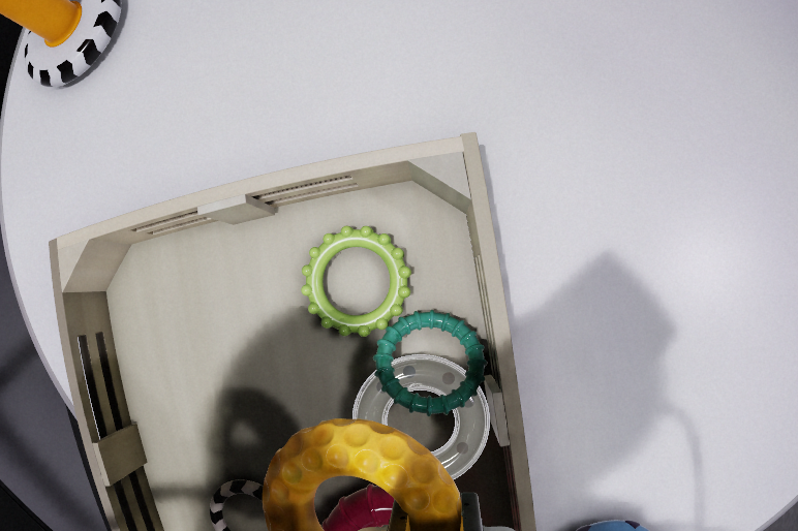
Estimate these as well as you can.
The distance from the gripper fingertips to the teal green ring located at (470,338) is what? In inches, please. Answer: 4.5 inches
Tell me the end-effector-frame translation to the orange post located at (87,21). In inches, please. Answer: 10.9 inches left, then 12.2 inches up, then 3.5 inches forward
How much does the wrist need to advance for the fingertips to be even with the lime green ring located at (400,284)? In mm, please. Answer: 98 millimeters
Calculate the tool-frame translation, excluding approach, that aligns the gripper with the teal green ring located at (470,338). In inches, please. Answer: 0.8 inches right, then 2.5 inches up
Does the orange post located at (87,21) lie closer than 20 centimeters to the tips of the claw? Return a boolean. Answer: false
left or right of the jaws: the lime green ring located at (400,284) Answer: left
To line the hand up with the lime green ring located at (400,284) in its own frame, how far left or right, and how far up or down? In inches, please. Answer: 0.9 inches left, then 3.8 inches up
